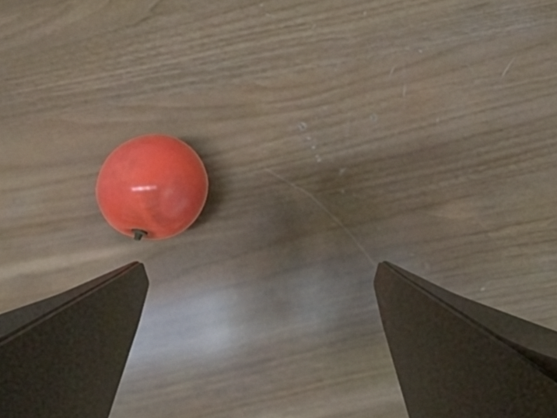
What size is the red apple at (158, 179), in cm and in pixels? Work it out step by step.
Actual size: about 5.6 cm
Edges: (112, 226), (191, 148)
Size in the image = sqrt((191 - 112)^2 + (226 - 148)^2) = 111 px
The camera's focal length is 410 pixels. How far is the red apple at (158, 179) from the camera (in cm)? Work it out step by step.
Distance from the camera = focal length * actual size / size in the image = 410 * 5.6 / 111 = 20.7 cm
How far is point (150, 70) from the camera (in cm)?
27.0
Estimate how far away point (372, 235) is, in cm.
24.5
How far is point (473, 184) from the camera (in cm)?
25.0
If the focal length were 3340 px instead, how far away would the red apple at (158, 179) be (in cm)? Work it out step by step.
Distance from the camera = focal length * actual size / size in the image = 3340 * 5.6 / 111 = 168.5 cm
